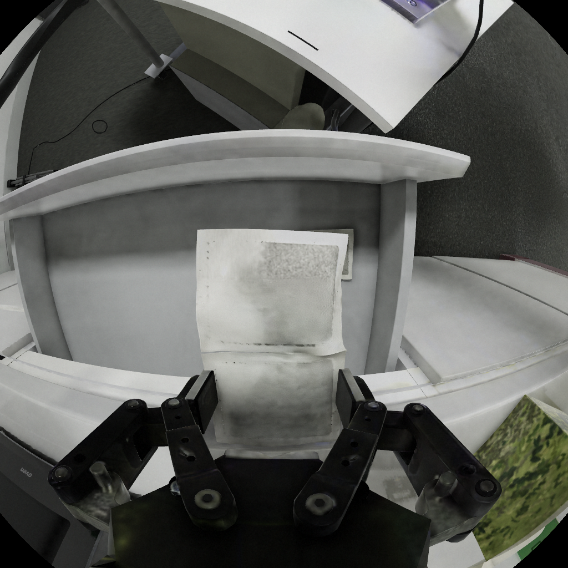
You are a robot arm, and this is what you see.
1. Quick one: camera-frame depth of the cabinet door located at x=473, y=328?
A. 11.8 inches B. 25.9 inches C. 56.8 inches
A
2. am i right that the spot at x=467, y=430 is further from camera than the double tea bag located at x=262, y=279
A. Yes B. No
A
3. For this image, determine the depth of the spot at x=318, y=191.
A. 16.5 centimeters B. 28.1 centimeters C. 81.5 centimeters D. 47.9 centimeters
B
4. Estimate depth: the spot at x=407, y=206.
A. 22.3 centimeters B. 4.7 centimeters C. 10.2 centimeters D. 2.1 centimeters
A
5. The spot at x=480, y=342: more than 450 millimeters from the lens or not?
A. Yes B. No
B
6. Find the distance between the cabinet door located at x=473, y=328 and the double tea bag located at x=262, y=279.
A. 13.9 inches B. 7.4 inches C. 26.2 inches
A
